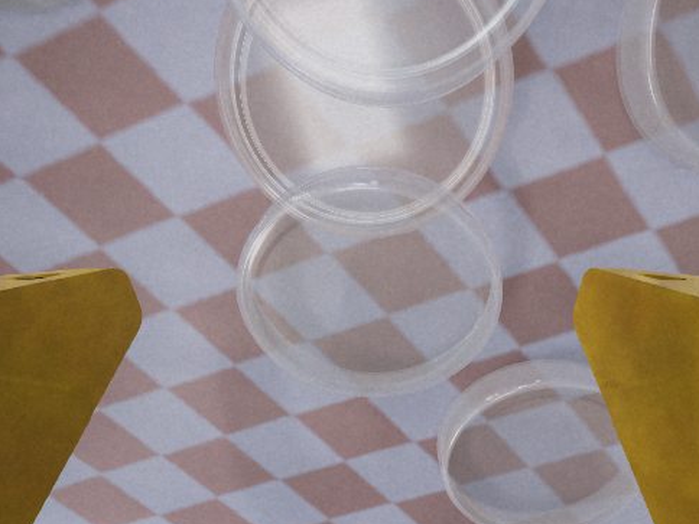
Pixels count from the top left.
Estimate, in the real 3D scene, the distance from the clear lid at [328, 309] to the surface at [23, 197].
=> 11.4 cm
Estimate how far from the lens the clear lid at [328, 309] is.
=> 11.9 cm
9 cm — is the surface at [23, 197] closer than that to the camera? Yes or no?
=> no
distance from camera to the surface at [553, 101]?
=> 10.5 cm
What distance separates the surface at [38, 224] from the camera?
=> 14.3 cm
